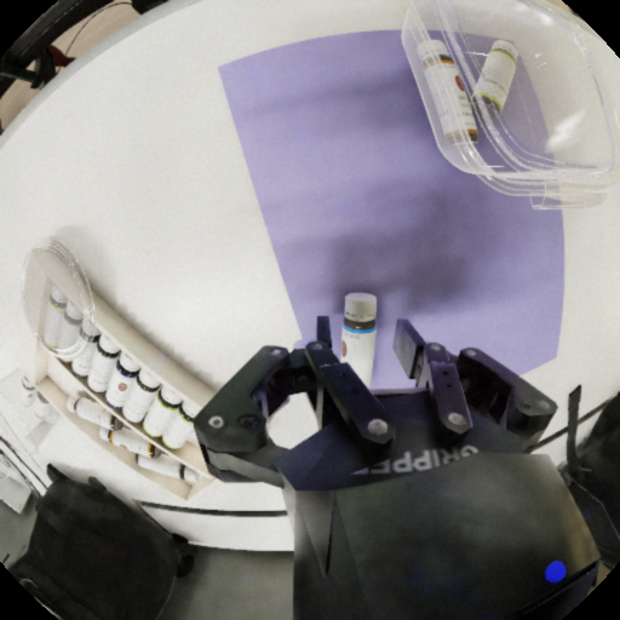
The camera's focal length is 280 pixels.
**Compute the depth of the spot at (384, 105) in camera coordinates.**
Somewhere near 14.7 centimeters.

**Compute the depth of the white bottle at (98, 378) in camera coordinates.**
Somewhere near 20.0 centimeters.

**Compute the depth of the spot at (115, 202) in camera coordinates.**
Somewhere near 17.1 centimeters.

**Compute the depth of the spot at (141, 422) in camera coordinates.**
Somewhere near 22.8 centimeters.

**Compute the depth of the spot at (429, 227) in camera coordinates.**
Somewhere near 17.7 centimeters.

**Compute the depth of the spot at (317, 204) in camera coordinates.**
Somewhere near 17.3 centimeters.

